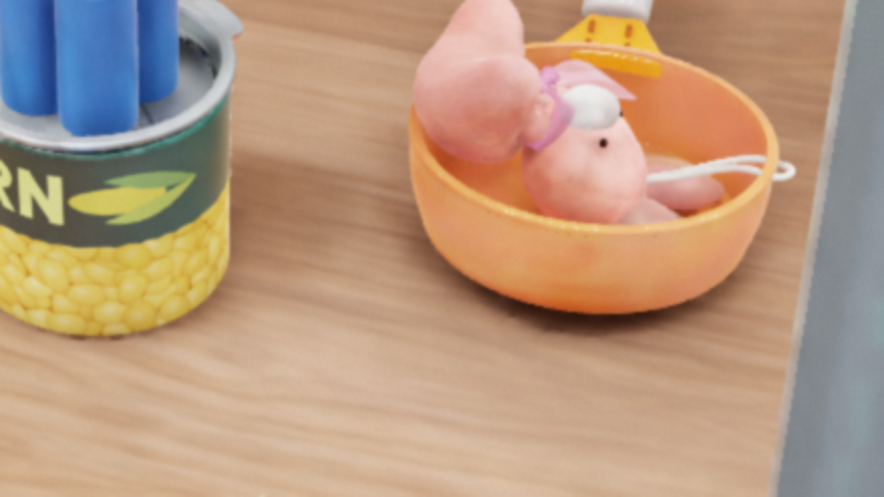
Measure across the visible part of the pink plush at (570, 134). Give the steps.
True size: about 7.7 cm
Edges: (433, 48), (690, 209)
Size in the image = sqrt((690 - 433)^2 + (209 - 48)^2) = 303 px
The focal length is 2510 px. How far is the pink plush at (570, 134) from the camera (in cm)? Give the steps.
Depth = focal length * true size / size in the image = 2510 * 7.7 / 303 = 63.8 cm
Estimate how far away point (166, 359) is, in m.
0.589
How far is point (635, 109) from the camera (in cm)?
65.0
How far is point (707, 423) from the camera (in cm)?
57.3
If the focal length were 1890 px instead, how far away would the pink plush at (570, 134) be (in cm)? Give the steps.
Depth = focal length * true size / size in the image = 1890 * 7.7 / 303 = 48.0 cm
